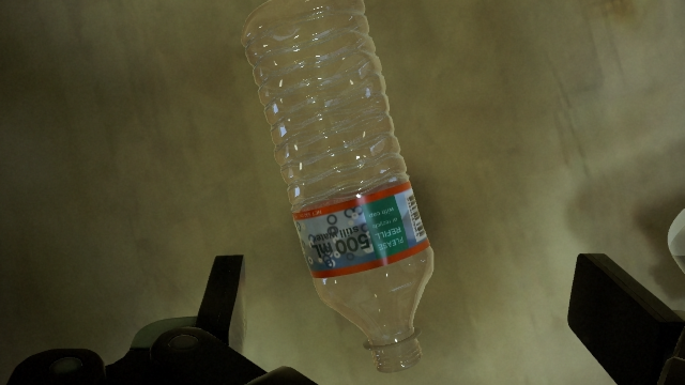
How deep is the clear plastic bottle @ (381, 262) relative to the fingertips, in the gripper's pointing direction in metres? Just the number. 0.111
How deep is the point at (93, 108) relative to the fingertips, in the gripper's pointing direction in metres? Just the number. 0.251
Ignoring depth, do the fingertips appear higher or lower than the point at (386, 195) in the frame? lower
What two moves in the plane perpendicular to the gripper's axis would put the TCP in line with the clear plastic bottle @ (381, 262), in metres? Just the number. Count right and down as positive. (0.012, 0.050)
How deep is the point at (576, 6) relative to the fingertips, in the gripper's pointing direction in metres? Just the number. 0.160
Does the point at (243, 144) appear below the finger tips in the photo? no
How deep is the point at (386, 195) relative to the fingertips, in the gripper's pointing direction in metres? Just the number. 0.123
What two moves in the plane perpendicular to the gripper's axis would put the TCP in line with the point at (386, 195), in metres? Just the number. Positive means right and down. (0.016, 0.020)
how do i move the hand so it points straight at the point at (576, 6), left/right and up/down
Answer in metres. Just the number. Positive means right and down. (0.117, -0.066)
